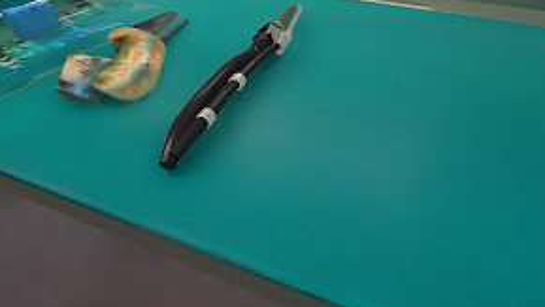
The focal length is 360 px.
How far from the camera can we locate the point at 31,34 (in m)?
0.237

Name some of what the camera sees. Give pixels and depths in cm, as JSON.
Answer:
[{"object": "black soldering iron", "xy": [174, 145], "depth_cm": 15.6}, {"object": "small blue block", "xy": [17, 21], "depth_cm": 22.8}]

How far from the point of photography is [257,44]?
23.1cm

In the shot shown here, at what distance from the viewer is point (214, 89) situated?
185mm

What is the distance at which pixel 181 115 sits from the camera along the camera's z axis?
16.6cm

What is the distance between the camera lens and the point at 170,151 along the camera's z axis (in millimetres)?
154

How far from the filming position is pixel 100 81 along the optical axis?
0.614ft

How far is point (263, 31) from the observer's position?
0.244 metres

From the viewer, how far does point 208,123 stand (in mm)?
169
